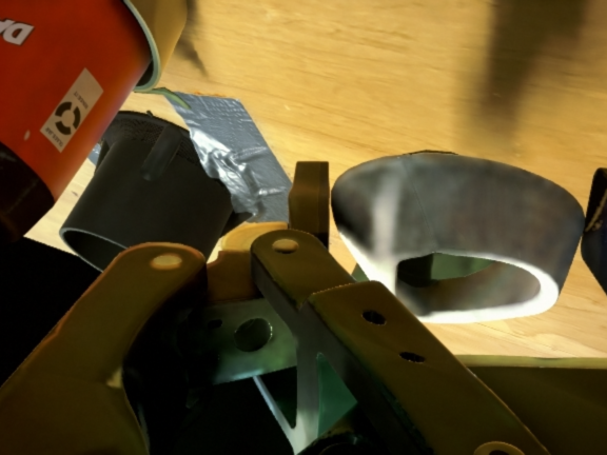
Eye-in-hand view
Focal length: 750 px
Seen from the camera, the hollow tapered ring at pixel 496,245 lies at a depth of 5.0 inches.
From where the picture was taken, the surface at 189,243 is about 15.8 inches away.
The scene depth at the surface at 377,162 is 4.9 inches.
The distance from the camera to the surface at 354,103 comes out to 12.2 inches.
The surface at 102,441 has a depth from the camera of 3.1 inches.
